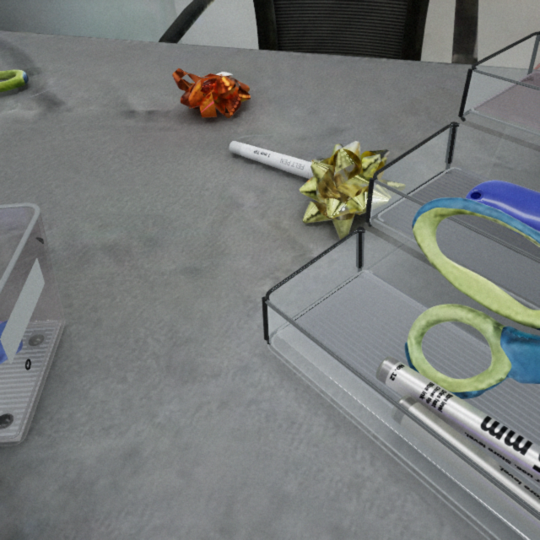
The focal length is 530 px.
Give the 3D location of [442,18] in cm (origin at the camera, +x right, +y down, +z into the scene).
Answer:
(52.1, -76.0, 160.8)

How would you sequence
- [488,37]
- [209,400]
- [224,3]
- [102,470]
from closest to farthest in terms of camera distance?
[102,470]
[209,400]
[488,37]
[224,3]

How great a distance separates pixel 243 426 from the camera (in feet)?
0.817

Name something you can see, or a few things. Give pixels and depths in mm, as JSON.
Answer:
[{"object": "orange bow", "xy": [211, 99], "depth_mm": 471}, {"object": "white marker", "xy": [268, 155], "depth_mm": 411}, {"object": "gold bow", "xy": [341, 180], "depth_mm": 358}]

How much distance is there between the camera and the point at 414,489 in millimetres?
221

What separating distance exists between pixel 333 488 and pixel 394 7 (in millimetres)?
1174

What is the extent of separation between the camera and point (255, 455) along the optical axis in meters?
0.238

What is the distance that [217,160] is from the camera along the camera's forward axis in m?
0.432

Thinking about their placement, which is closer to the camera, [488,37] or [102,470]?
[102,470]

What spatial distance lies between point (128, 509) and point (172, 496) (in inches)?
0.73

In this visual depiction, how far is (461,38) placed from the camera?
0.911 metres

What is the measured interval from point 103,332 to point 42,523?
10.5 centimetres

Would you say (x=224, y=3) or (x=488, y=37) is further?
(x=224, y=3)

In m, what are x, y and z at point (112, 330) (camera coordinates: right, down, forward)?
(-0.089, 0.034, 0.301)

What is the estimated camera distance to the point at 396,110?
472 mm

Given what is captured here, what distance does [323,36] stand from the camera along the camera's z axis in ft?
4.145

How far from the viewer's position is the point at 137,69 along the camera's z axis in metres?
0.594

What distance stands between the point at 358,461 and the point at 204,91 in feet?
1.155
